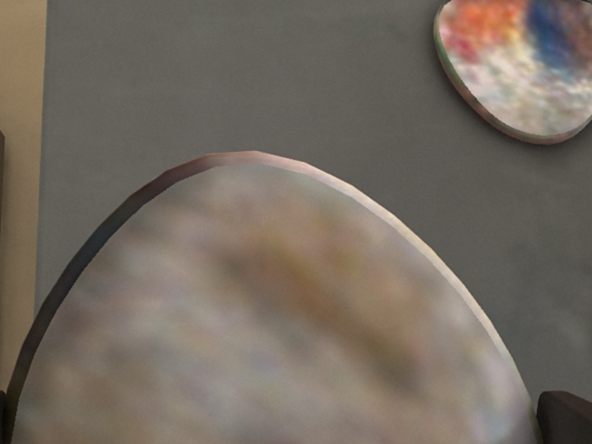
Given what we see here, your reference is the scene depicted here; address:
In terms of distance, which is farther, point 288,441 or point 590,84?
point 590,84

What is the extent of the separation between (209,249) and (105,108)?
210mm

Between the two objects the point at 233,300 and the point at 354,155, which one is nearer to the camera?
the point at 233,300

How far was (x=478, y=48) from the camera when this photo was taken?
0.29m

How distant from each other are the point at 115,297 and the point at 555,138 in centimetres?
22.6

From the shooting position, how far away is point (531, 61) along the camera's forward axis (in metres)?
0.29

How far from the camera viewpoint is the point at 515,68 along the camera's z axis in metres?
0.29

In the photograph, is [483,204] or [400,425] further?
[483,204]

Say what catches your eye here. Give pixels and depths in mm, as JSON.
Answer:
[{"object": "flat rounded token", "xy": [548, 79], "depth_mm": 288}]

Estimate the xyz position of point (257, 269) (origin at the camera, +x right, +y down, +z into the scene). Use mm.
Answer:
(-4, 5, 93)

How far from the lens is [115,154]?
0.934 ft

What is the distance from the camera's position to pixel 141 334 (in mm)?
91

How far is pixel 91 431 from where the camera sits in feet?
0.30

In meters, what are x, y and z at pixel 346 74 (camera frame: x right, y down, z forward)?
(0.018, -0.052, 0.298)

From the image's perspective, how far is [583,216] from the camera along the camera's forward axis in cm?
28.6

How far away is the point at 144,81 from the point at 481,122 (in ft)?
0.39

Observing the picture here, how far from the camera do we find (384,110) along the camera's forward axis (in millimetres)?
294

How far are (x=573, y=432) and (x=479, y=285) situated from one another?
19.3 centimetres
